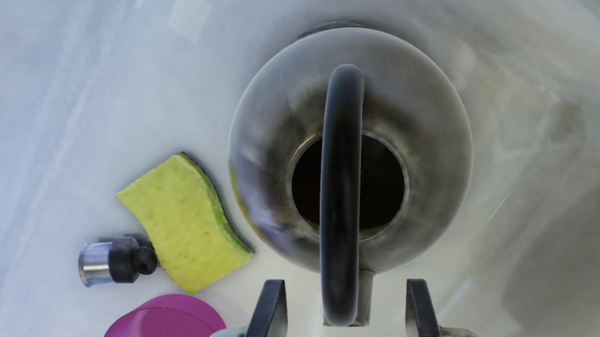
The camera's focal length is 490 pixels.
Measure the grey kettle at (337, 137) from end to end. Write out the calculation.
Real span ≈ 17.0 cm
Opposite edges: (276, 54), (423, 253)
Span in pixels = √((423 − 276)² + (253 − 54)²) = 247 px
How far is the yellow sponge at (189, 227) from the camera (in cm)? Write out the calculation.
Real span ≈ 11.5 cm
Opposite edges: (150, 170), (222, 276)
Span in pixels = √((222 − 150)² + (276 − 170)²) = 128 px
Depth = focal length × real span ÷ span in pixels = 490 × 11.5 ÷ 128 = 44.0 cm
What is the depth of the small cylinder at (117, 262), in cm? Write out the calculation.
Real span ≈ 4.1 cm
Opposite edges: (115, 238), (120, 283)
Span in pixels = √((120 − 115)² + (283 − 238)²) = 45 px
Depth = focal length × real span ÷ span in pixels = 490 × 4.1 ÷ 45 = 44.6 cm
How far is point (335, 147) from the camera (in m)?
0.211
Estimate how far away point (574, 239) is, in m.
0.385
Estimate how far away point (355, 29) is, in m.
0.349
